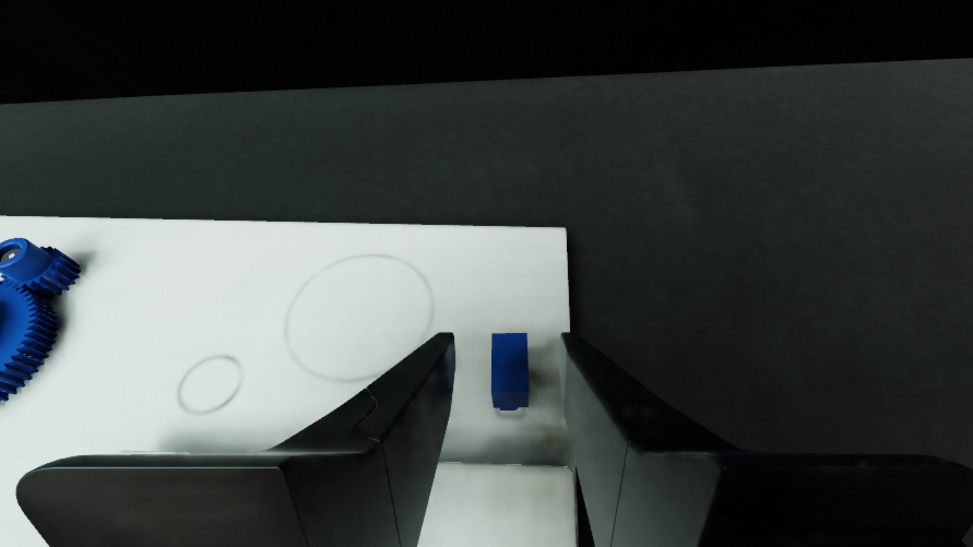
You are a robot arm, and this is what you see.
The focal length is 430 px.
Operator: Is pixel (129, 414) positioned less than 100 mm from the arm's fingertips?
Robot: No.
Operator: Is pixel (79, 174) positioned less than 100 mm from the arm's fingertips?
Robot: No.
Operator: Is pixel (341, 308) positioned less than 40 mm from the arm's fingertips?
Robot: No.
